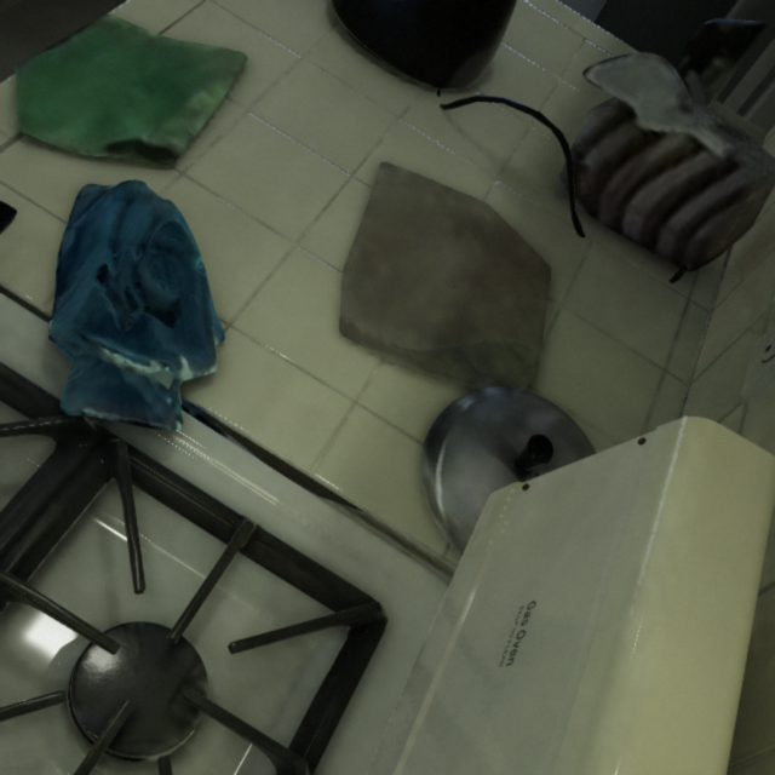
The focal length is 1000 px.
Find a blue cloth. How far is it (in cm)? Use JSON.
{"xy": [141, 262], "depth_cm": 69.2}
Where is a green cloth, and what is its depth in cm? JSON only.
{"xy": [82, 105], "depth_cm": 81.1}
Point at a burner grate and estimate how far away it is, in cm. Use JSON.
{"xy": [120, 463], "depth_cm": 63.6}
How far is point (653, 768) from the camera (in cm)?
37.9
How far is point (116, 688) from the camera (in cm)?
58.4
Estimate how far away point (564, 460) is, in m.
0.76
